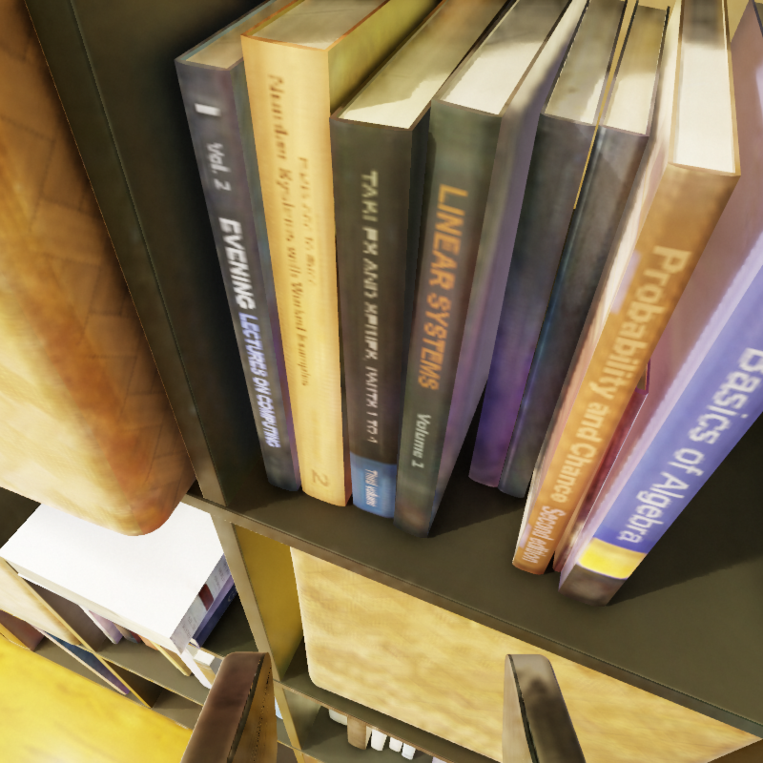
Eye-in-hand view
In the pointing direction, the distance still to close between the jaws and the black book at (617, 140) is 11 centimetres.
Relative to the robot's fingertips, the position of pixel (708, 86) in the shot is higher.
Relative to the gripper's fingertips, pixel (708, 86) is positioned 10 centimetres right, 12 centimetres up and 11 centimetres forward.
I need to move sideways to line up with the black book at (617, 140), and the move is 7 centimetres right.
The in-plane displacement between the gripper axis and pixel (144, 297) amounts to 9 centimetres left and 6 centimetres up.
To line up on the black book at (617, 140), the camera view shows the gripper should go up.
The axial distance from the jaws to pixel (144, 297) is 14 centimetres.
